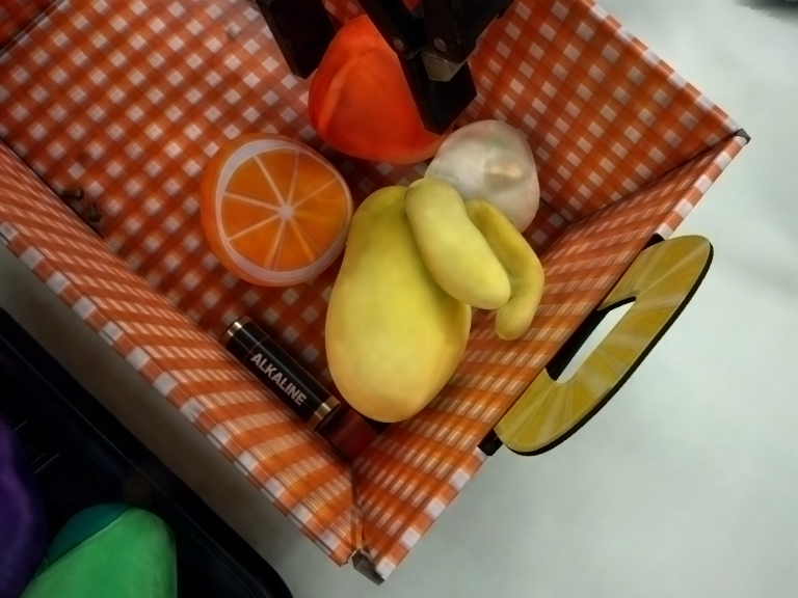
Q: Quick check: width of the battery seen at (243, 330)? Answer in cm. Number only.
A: 1.4
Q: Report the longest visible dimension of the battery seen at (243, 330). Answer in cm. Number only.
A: 5.0
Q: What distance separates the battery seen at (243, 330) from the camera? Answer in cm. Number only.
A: 34.8
